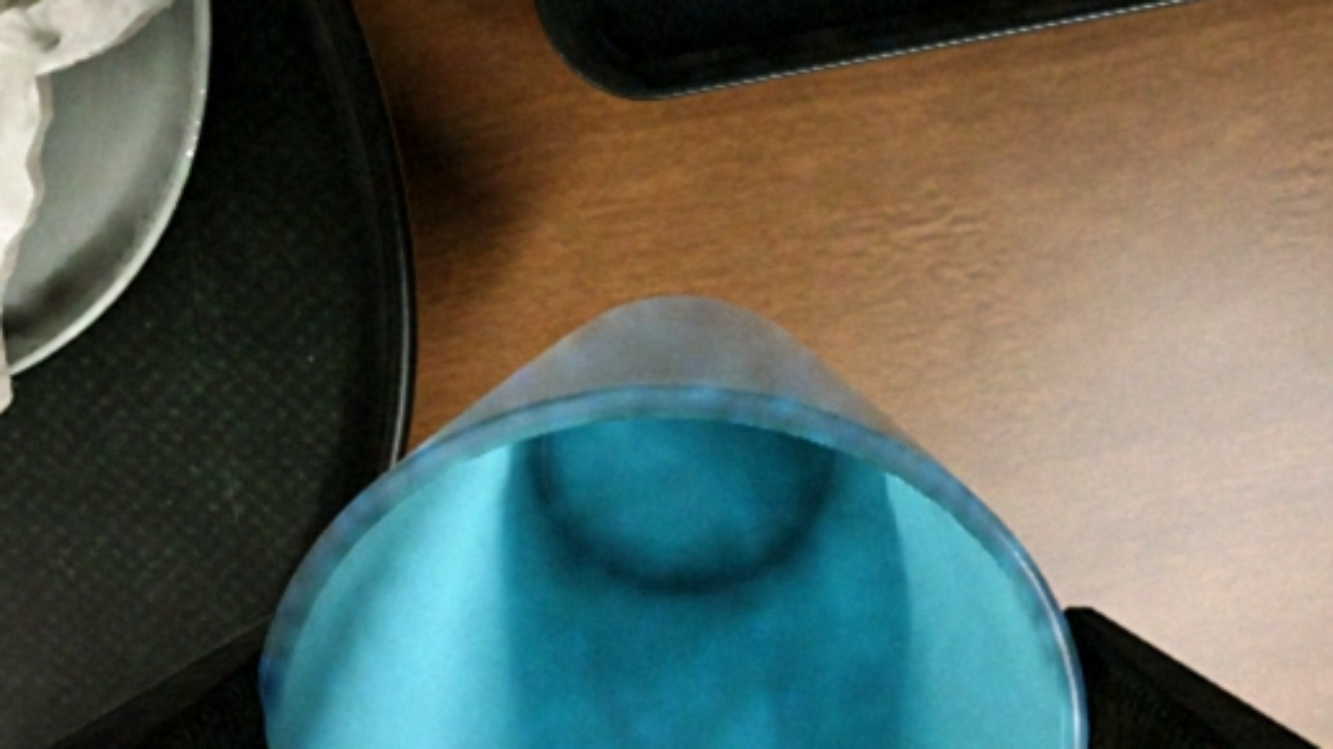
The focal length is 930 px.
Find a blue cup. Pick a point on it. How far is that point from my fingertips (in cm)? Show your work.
Where the fingertips would meet: pixel (671, 660), depth: about 9.7 cm
Blue cup: pixel (528, 737), depth: about 12.8 cm
Ahead = object depth - fingertip depth = 12.8 - 9.7 = 3.1 cm
Right of the fingertips: about -2.0 cm
Down from the fingertips: about 1.8 cm
Distance = sqrt(ahead^2 + right^2 + down^2) = sqrt(3.1^2 + (-2.0)^2 + 1.8^2) = 4.1 cm
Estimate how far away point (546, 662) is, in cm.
14.1
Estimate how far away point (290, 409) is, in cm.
23.6
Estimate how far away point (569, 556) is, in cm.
16.3
